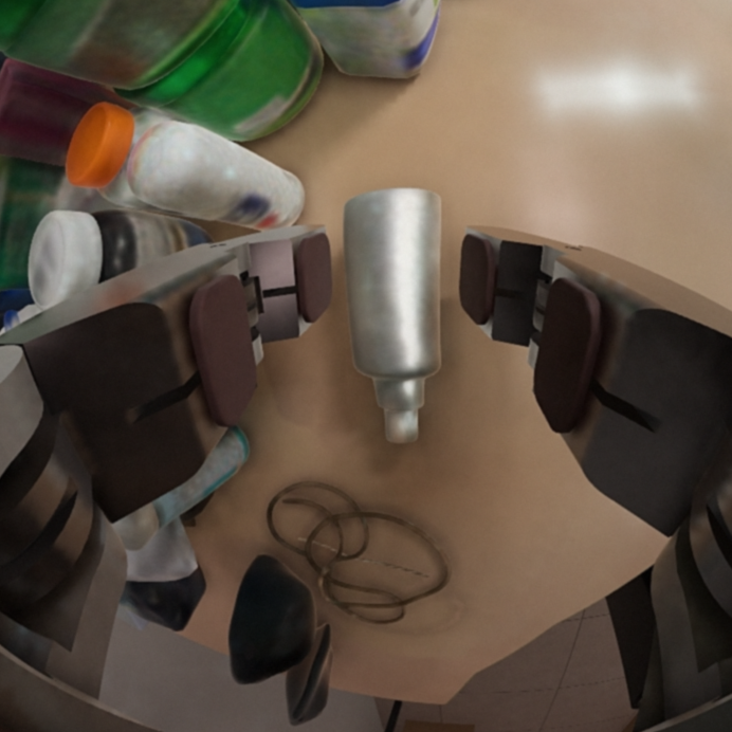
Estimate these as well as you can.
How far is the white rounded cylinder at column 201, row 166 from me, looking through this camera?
0.110 m

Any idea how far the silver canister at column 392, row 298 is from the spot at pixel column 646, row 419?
0.116 m

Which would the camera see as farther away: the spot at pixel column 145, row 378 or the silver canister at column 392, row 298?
the silver canister at column 392, row 298

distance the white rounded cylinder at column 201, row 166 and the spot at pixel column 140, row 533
0.161 m

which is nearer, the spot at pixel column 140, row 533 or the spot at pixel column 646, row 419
the spot at pixel column 646, row 419

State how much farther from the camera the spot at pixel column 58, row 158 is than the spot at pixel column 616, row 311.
0.092 m

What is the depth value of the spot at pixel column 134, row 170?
0.103 m

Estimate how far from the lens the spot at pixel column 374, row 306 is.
0.152 m

